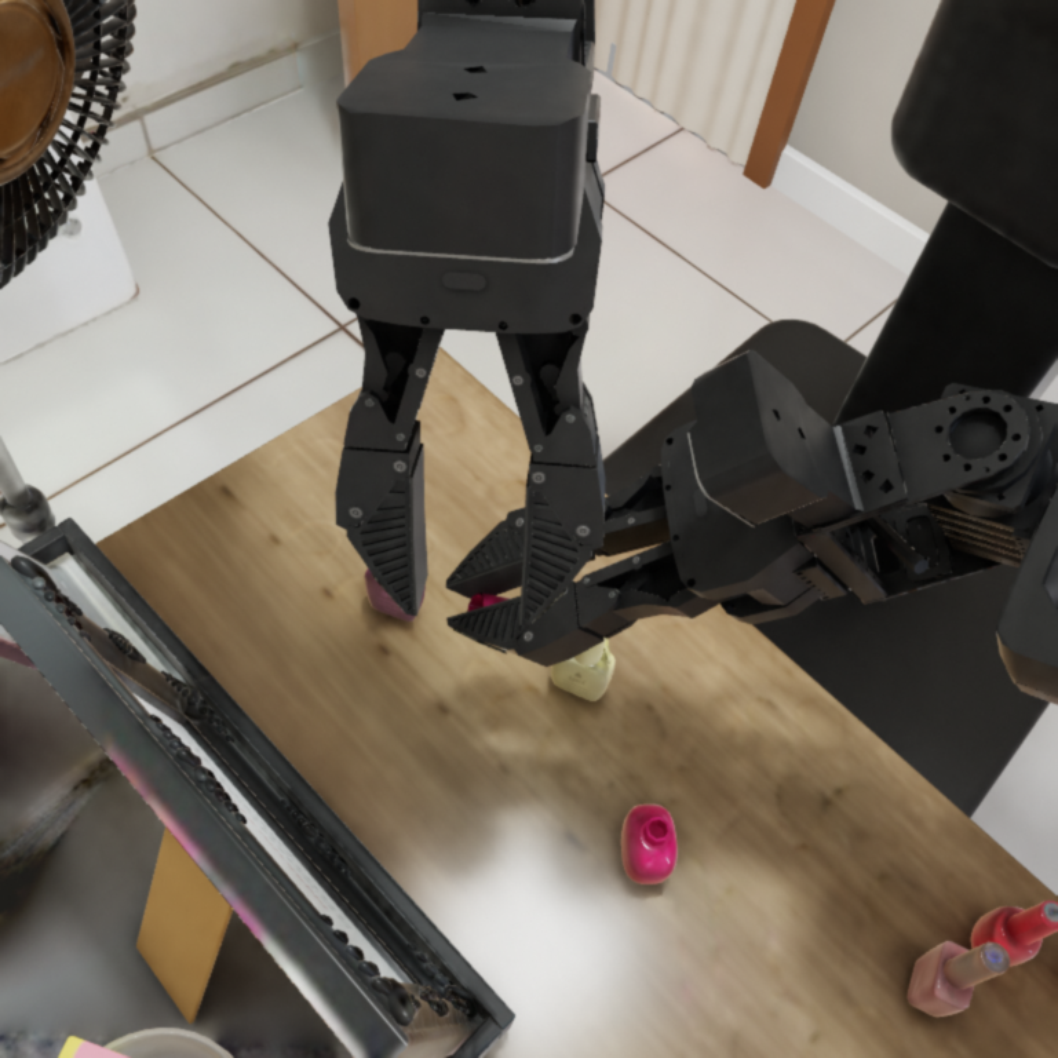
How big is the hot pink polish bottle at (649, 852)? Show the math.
True span ≈ 4.2 cm
Edges: (649, 804), (649, 884)
Span in the image = 884 - 804 = 80 px
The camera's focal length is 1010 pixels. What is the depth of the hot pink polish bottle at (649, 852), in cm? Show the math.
Depth = focal length · true span / span in the image = 1010 · 4.2 / 80 = 53.0 cm
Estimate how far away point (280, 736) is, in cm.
60.3
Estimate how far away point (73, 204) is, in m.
0.69
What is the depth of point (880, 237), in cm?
197.9
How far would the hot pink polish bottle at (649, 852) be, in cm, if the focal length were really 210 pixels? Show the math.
Depth = focal length · true span / span in the image = 210 · 4.2 / 80 = 11.0 cm
